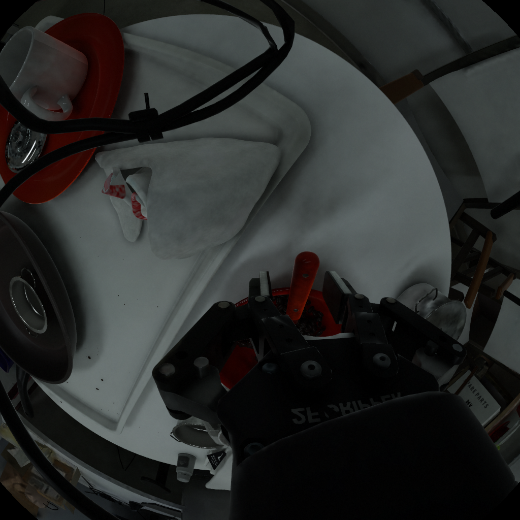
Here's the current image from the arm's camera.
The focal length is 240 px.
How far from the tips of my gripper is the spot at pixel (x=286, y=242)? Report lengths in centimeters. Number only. 8.7
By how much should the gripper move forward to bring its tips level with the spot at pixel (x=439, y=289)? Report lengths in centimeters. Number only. 8.6
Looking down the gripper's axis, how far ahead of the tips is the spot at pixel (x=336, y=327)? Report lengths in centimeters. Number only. 5.6
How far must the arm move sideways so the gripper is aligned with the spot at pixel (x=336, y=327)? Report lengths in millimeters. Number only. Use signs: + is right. 64
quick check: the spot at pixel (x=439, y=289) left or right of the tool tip right
